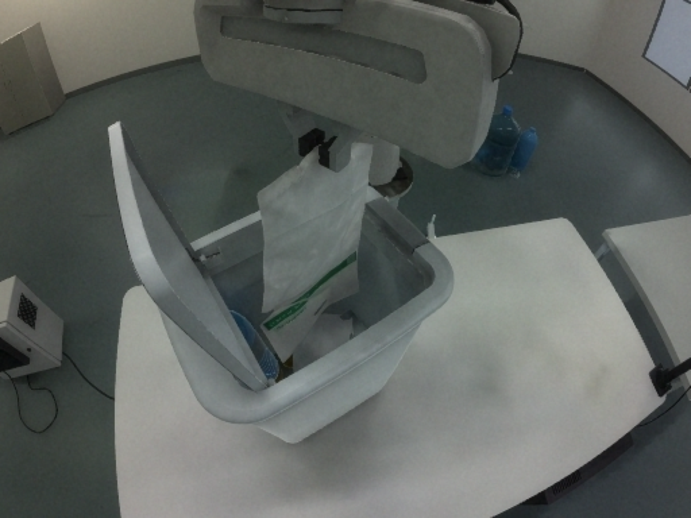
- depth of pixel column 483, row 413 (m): 0.536
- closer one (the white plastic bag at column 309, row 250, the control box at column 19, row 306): white plastic bag
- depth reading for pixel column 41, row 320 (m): 1.113
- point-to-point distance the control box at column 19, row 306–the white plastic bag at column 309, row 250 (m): 1.546
